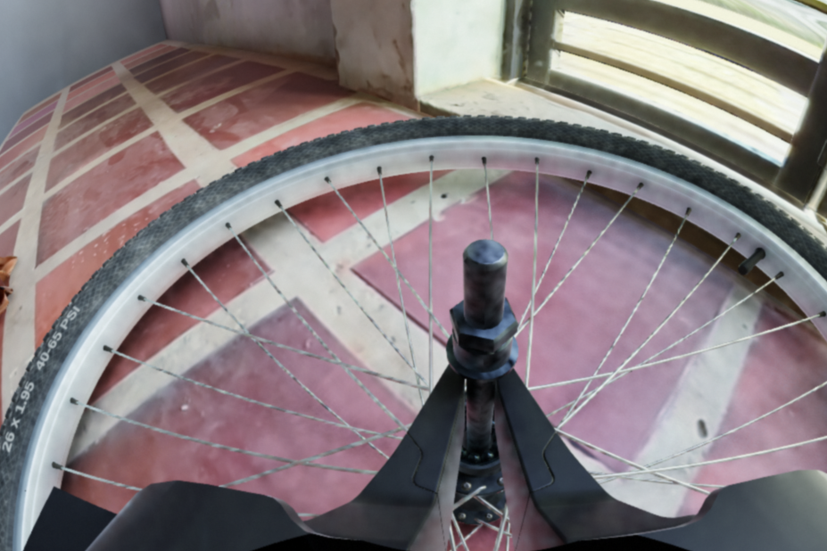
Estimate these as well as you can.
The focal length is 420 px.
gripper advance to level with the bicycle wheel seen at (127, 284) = 10.5 cm
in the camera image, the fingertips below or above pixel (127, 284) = Below
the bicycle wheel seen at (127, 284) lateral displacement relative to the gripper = Left by 25.3 cm
